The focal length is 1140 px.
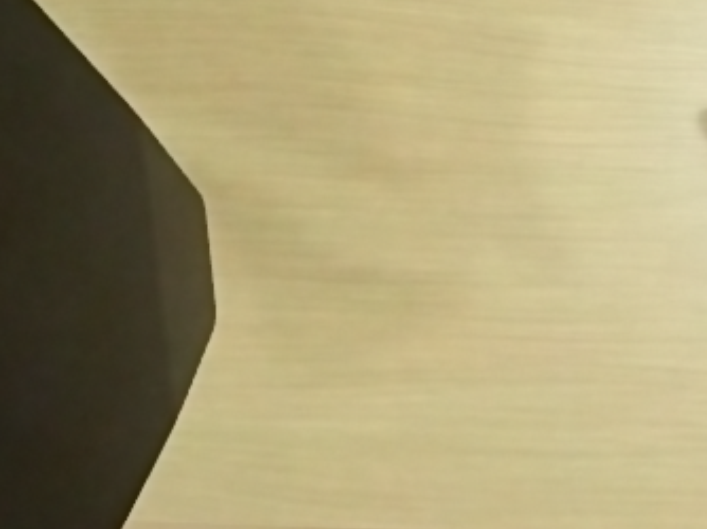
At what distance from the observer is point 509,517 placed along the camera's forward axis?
41.9 centimetres

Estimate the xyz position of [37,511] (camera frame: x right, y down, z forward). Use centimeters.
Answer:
(-1.6, 1.3, 6.4)

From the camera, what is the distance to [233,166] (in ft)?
1.551

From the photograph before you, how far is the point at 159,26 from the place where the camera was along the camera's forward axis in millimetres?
496

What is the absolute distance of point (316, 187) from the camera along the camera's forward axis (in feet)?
1.529

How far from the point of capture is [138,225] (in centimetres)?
7.6

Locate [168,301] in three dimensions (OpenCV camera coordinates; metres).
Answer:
(-0.013, 0.002, 0.083)

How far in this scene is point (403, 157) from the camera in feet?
1.529

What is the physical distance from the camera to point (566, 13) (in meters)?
0.479

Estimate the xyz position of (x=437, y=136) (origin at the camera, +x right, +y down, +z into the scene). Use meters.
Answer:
(0.035, -0.053, 0.467)

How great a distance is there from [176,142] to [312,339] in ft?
0.336

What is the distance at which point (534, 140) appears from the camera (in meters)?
0.462

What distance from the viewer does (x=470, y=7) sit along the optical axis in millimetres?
484
